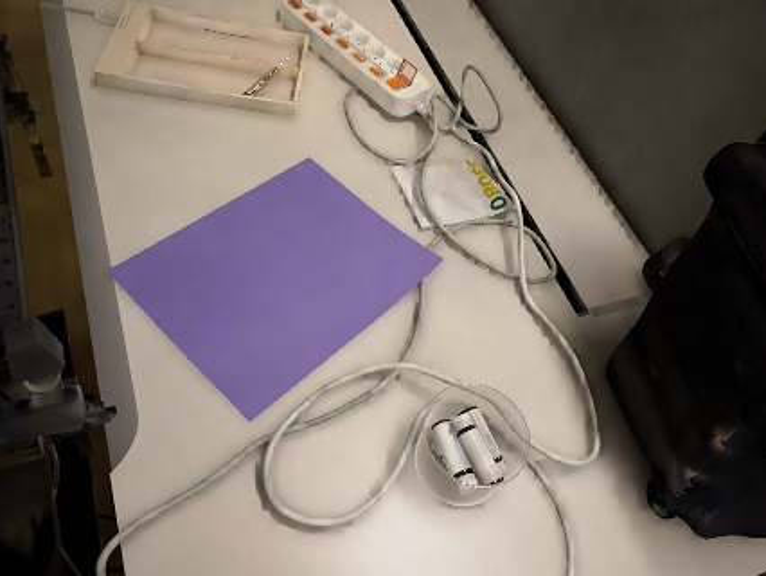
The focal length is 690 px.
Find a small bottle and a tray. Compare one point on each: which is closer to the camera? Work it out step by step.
Small bottle: at (464, 427), depth ≈ 71.0 cm
Tray: at (175, 62), depth ≈ 104.9 cm
Depths: 71.0 < 104.9
Closer: small bottle
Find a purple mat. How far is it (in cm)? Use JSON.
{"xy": [288, 276], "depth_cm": 85.5}
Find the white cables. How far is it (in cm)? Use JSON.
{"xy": [373, 499], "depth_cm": 68.2}
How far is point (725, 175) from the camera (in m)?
0.65
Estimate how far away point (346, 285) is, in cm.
86.4
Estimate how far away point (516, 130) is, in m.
1.11
